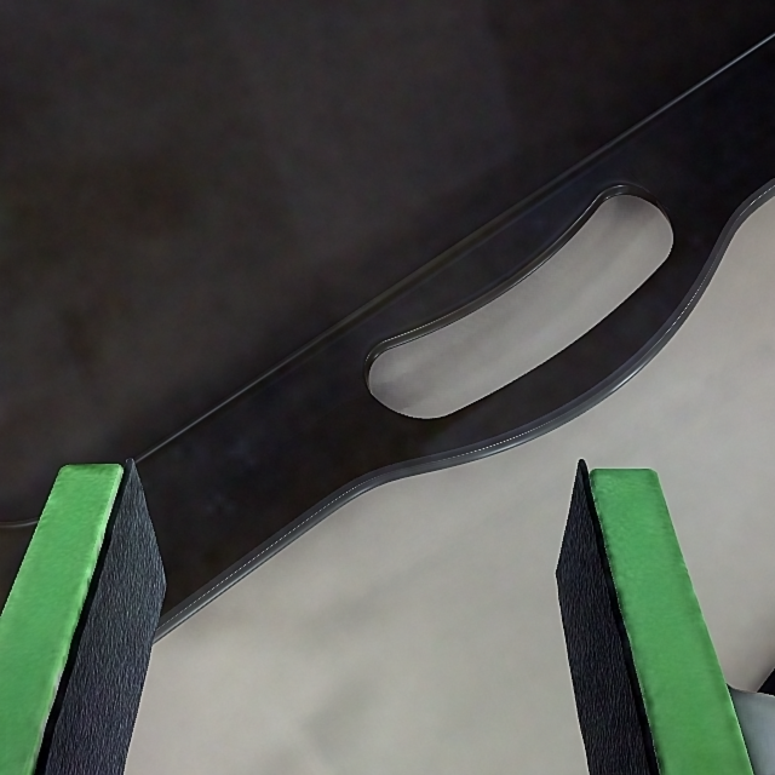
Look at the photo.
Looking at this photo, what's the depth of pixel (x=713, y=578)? ~29.5 cm.
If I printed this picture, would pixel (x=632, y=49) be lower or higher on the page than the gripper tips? Higher.
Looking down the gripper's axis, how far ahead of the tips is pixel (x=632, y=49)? ~13.2 cm.
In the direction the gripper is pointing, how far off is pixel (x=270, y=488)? ~5.3 cm.
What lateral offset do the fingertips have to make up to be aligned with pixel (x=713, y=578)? Right by 11.6 cm.
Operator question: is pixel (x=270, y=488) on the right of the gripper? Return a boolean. False
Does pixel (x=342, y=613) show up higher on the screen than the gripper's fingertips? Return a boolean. False.
